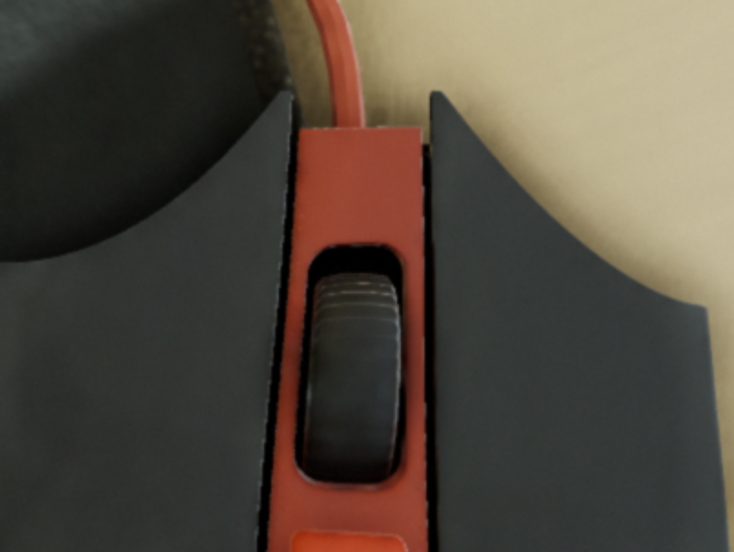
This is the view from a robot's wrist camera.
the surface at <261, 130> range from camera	76 mm.
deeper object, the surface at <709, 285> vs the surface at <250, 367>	The surface at <709, 285>.
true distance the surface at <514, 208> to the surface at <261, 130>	24 mm.
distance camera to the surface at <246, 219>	73 mm.
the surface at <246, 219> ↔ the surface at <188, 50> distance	28 mm.
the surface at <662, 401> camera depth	74 mm.
